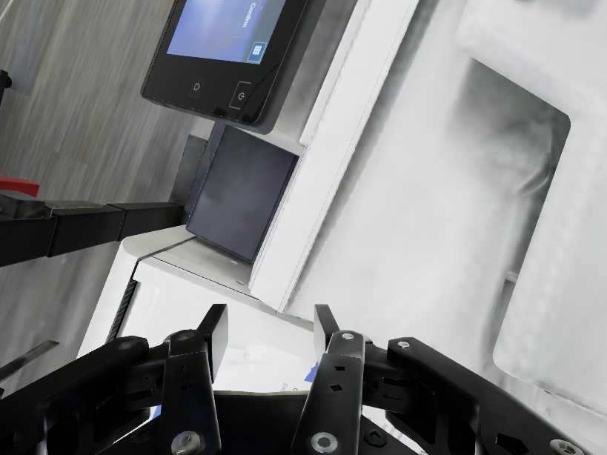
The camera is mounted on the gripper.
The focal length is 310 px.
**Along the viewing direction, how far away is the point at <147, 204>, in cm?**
89.6 centimeters.

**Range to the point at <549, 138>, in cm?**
27.1 centimeters.

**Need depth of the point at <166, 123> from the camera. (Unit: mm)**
1206 millimeters.

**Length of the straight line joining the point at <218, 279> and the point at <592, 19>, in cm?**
33.1 centimeters.

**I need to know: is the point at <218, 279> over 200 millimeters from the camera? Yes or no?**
Yes.

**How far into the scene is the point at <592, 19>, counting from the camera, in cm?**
17.7 centimeters.

